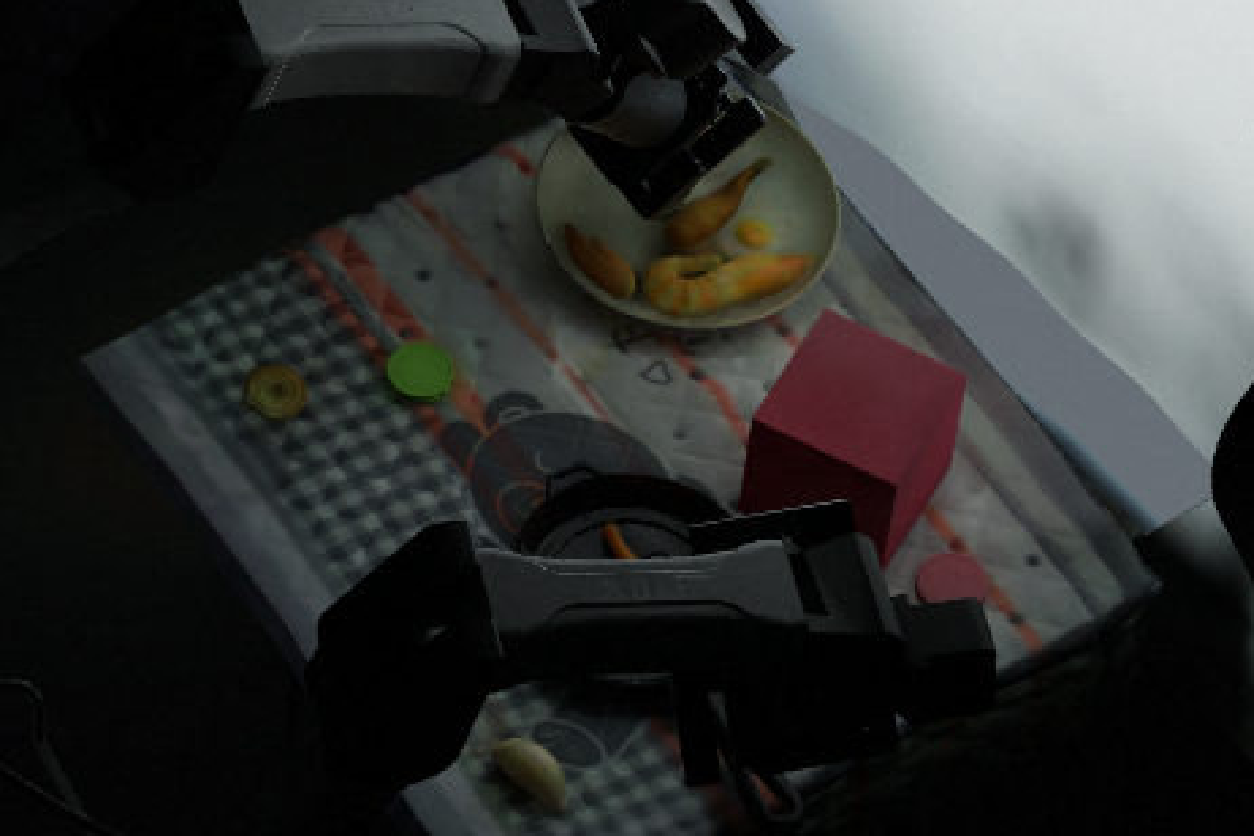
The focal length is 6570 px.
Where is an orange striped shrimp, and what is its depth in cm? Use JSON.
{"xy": [701, 299], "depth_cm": 417.7}
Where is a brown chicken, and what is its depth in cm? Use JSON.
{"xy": [698, 223], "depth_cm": 420.8}
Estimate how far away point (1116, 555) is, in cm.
410.6
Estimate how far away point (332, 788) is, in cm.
356.9
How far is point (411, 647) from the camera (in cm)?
354.0
